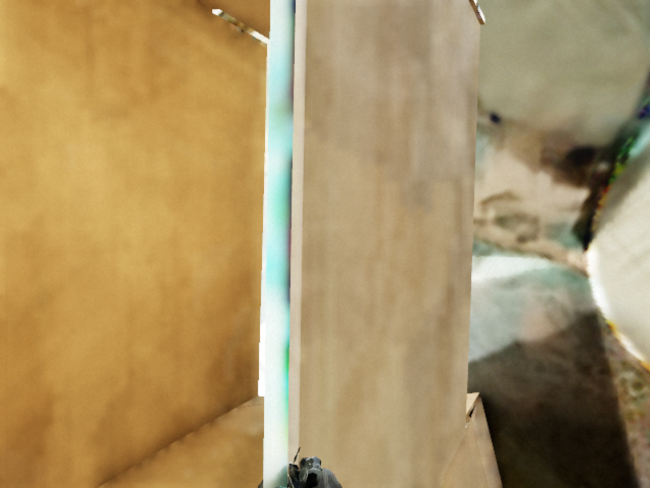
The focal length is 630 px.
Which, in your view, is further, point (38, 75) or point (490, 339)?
point (490, 339)

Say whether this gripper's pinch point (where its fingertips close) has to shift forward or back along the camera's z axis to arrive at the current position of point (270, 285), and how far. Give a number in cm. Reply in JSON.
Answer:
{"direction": "back", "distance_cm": 1.8}

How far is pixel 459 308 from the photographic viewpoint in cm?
35.1

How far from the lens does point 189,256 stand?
358 mm

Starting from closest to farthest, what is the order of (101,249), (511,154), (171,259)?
1. (101,249)
2. (171,259)
3. (511,154)

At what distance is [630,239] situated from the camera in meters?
0.522

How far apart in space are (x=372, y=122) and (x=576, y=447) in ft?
1.523

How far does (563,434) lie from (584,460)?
1.06 inches

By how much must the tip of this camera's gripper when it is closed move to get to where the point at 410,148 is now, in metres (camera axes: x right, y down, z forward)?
(0.036, -0.075, 0.143)

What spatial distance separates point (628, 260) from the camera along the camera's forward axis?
0.524 m

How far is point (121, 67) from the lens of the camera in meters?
0.299

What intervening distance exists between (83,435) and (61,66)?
0.163 metres

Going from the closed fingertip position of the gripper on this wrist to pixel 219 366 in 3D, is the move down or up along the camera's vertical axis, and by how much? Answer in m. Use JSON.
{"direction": "down", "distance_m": 0.039}

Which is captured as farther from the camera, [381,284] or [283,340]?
[381,284]

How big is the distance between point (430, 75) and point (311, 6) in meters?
0.125

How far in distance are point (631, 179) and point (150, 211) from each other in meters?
0.397

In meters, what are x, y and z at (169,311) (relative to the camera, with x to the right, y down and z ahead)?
(-0.085, 0.037, 0.342)

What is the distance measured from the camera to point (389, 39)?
0.208 metres

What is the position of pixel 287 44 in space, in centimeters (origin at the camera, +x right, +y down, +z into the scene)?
(-0.4, -2.4, 7.5)

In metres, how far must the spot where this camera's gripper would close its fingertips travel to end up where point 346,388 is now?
0.086

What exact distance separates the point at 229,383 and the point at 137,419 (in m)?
0.093

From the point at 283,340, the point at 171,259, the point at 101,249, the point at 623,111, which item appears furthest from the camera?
the point at 623,111

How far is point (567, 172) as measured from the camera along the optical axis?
0.538 meters

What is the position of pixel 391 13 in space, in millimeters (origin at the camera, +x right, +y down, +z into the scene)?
(22, -77, 209)

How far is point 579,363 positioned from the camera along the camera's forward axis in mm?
544

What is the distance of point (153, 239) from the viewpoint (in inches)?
12.88

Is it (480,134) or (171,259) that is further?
(480,134)
